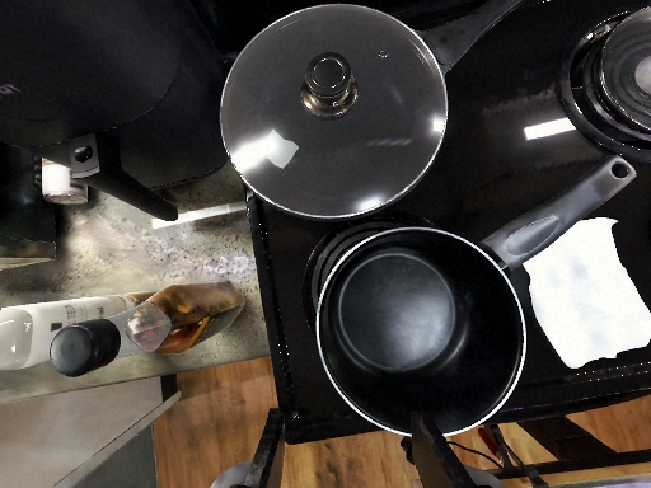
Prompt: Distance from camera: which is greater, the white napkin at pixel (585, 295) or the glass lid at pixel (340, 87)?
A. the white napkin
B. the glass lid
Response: A

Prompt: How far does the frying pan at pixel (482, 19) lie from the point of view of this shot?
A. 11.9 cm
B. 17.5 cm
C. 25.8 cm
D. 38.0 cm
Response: C

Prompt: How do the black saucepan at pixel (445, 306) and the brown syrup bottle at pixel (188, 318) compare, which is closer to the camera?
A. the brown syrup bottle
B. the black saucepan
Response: A

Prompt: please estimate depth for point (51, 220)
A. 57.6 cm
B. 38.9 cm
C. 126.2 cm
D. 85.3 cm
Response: B

